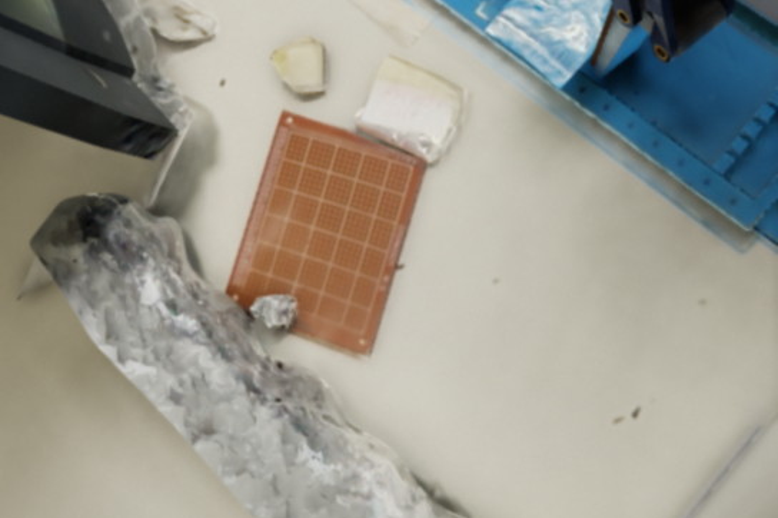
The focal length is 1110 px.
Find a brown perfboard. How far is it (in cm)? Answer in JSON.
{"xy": [302, 241], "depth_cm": 48.8}
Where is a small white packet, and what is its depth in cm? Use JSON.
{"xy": [408, 93], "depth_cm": 48.1}
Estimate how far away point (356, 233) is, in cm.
48.0
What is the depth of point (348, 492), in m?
0.42
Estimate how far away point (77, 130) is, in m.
0.41
